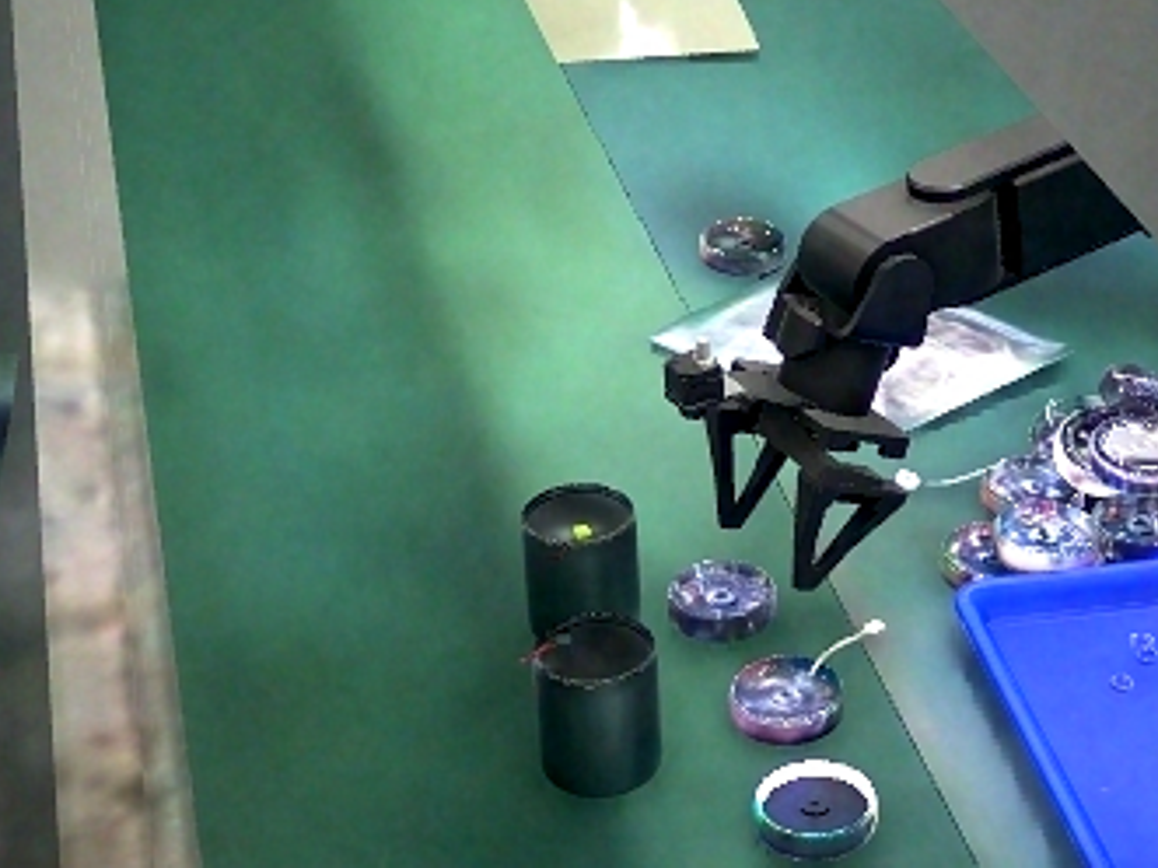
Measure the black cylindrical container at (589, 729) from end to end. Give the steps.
Real size ≈ 9.7 cm
Edge pixels: (579, 616), (617, 793)
Size in pixels = √((617 - 579)² + (793 - 616)²) = 181 px
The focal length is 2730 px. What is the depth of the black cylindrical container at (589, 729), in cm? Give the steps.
Depth = focal length × real size / size in pixels = 2730 × 9.7 / 181 = 146.3 cm
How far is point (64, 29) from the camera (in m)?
2.461
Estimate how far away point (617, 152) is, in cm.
219.5
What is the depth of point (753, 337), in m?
1.887
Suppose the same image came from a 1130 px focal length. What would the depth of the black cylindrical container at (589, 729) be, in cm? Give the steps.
Depth = focal length × real size / size in pixels = 1130 × 9.7 / 181 = 60.6 cm
